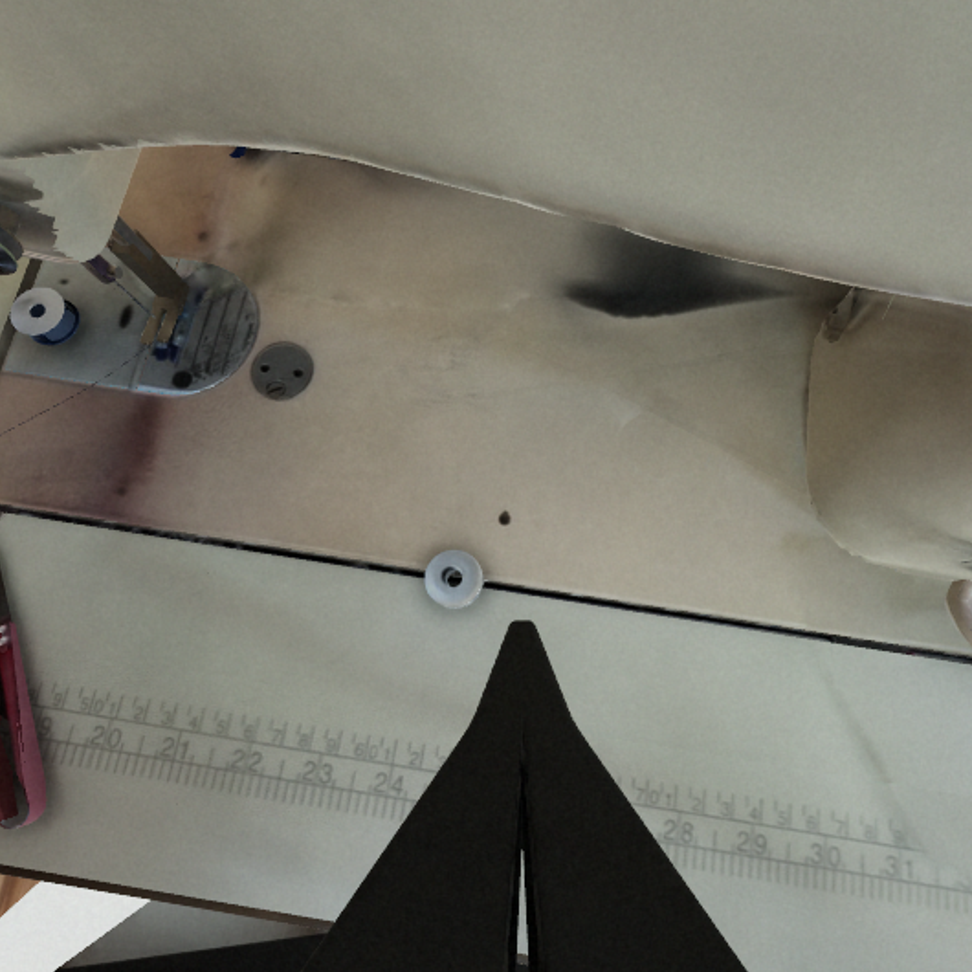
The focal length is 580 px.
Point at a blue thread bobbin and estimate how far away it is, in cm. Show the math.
Pixel: (48, 310)
Endpoints: (31, 337), (60, 294)
Span in pixels = √((60 - 31)² + (337 - 294)²) = 52 px
True span ≈ 2.1 cm
Distance = focal length · true span / span in pixels = 580 · 2.1 / 52 = 23.4 cm
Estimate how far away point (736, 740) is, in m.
0.206
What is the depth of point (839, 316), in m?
0.202
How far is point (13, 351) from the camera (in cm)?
23.6
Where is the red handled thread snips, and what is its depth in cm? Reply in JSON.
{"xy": [26, 747], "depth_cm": 19.6}
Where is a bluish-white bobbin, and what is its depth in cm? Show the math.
Pixel: (452, 595)
Endpoints: (425, 579), (483, 579)
Span in pixels = 483 - 425 = 58 px
True span ≈ 2.1 cm
Distance = focal length · true span / span in pixels = 580 · 2.1 / 58 = 21.0 cm
